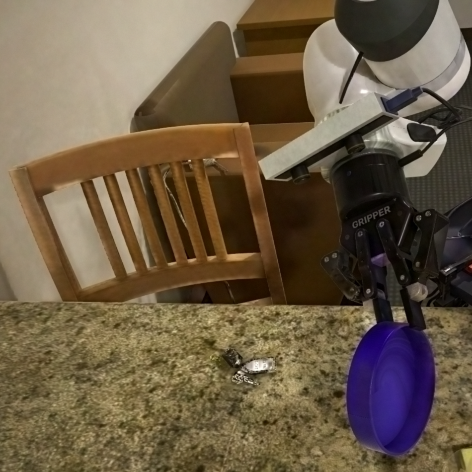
**Question:** Edge to edge, how wide is the wooden chair seen at x=32, y=200?
**Answer:** about 46.9 cm

**Question:** Find the depth of the wooden chair seen at x=32, y=200.
**Answer:** about 111.7 cm

